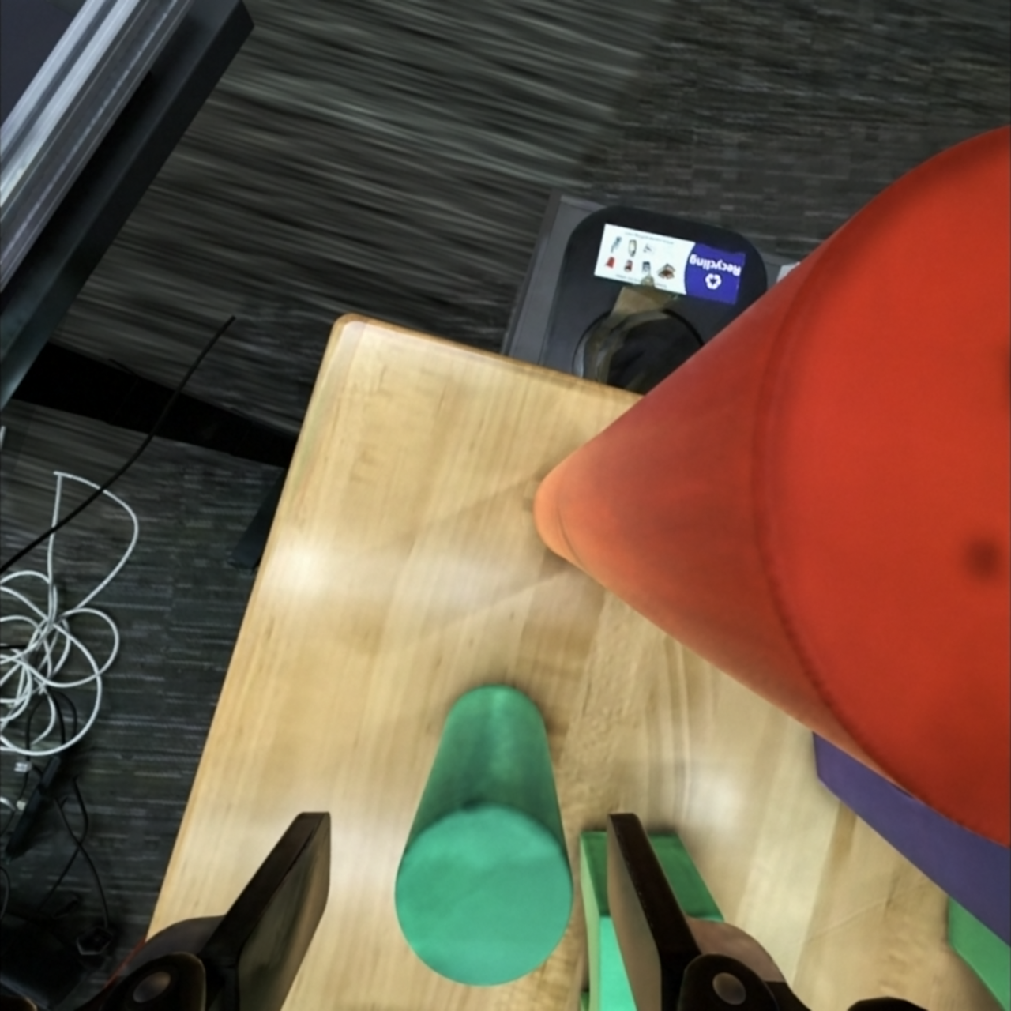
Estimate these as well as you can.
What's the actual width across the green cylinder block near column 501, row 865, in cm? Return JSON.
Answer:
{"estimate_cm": 3.5}
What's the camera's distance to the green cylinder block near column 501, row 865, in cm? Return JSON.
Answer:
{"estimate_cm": 9.7}
